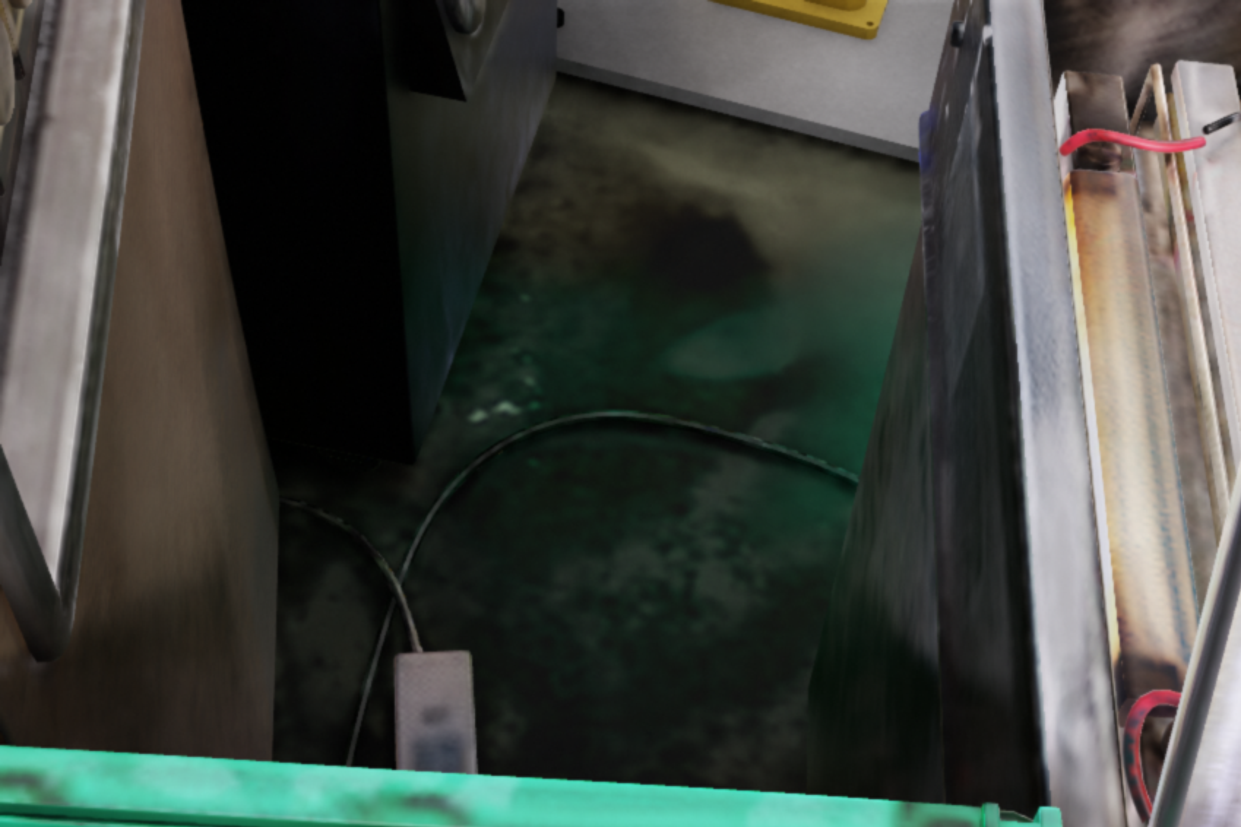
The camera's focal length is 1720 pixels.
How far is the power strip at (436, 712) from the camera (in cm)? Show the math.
Real size ≈ 5.1 cm
Opposite edges: (394, 715), (475, 711)
Size in the image = √((475 − 394)² + (715 − 711)²) = 81 px
Distance from the camera = focal length × real size / size in the image = 1720 × 5.1 / 81 = 108.3 cm
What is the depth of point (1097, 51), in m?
0.68
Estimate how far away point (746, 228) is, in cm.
145.1
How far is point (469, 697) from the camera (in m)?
1.12
